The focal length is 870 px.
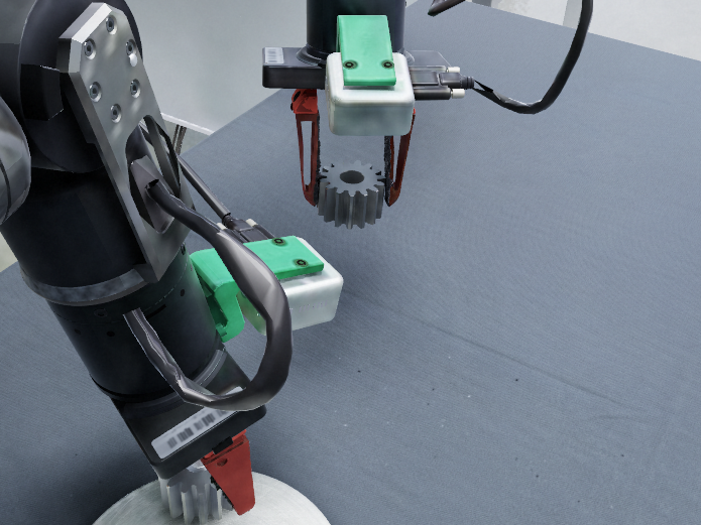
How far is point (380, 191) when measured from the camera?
53.8 cm

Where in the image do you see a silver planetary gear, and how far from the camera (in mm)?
(357,198), 532 mm

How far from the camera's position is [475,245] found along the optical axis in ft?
2.168

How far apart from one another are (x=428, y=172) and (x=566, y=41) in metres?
0.344

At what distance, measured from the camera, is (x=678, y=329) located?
59.4 cm

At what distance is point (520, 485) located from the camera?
484mm

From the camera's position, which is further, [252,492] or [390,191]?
[390,191]

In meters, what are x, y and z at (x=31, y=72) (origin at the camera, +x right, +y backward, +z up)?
(-0.089, -0.242, 0.053)

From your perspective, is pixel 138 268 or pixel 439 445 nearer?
pixel 138 268

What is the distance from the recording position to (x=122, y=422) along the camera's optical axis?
50.8 centimetres

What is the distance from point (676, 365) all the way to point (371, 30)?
0.978 ft

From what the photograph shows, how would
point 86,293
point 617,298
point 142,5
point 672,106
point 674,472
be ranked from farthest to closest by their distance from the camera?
point 142,5
point 672,106
point 617,298
point 674,472
point 86,293

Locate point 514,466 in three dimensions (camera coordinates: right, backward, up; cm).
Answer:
(9.4, -49.4, -11.6)

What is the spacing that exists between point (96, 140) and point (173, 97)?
155.8cm

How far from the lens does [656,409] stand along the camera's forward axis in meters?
0.533

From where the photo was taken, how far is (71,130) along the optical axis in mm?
267

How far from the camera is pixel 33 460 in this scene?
48.4cm

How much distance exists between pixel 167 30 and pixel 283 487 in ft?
4.534
